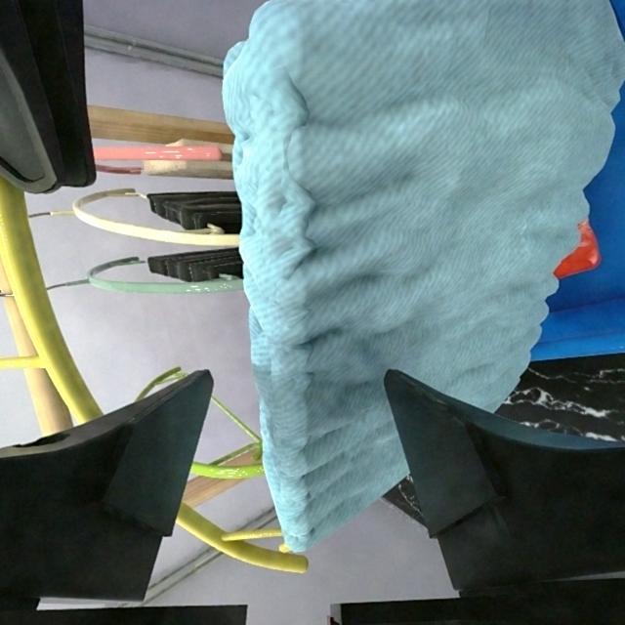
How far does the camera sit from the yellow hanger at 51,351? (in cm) Roughly 12.5 cm.
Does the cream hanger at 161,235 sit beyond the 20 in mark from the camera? No.
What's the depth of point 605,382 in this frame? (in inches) Roughly 14.3 in.
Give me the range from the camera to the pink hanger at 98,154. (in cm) Roughly 28.2 cm.
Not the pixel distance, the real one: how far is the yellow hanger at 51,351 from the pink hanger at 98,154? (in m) Roughly 0.248 m.
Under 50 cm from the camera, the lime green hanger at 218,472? Yes.
